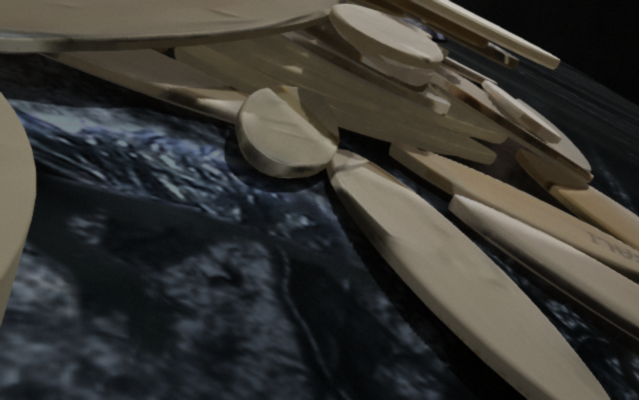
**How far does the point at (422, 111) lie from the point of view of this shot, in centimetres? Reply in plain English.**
I'd estimate 17.5 cm.

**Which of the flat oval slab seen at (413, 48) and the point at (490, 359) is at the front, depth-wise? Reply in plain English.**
Going with the point at (490, 359).

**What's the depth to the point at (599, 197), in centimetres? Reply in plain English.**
Estimated at 22.0 cm.

